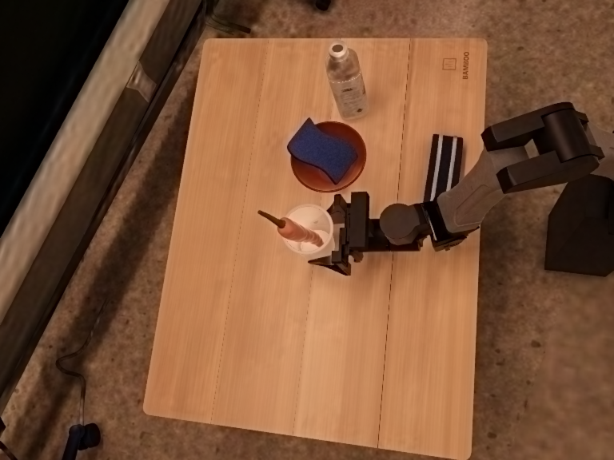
[INFO] the spot at pixel (273, 241) observed depth (inches): 48
[INFO] 3D distance between the orange vegetable near (301, 231) and the blue wavy block near (326, 157) (inches): 7
[INFO] the orange vegetable near (301, 231) distance to camera (inches): 41
[INFO] the blue wavy block near (326, 157) z distance from camera (inches): 46
